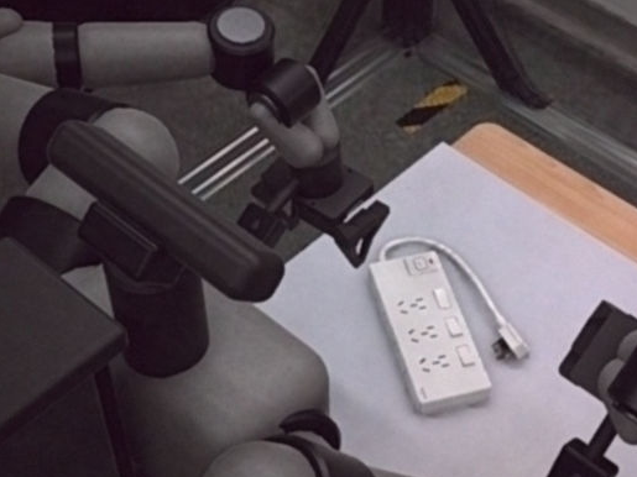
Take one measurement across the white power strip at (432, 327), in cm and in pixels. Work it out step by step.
Real span ~ 8.9 cm
Edges: (392, 342), (462, 317)
Span in the image = sqrt((462 - 392)**2 + (342 - 317)**2) = 74 px
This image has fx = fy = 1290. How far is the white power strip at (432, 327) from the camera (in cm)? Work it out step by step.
Distance = focal length * real span / span in the image = 1290 * 8.9 / 74 = 155.1 cm
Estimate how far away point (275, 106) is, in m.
1.217
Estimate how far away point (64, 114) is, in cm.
99.8
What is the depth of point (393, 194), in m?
1.674
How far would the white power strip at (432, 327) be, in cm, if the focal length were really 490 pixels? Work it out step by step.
Distance = focal length * real span / span in the image = 490 * 8.9 / 74 = 58.9 cm
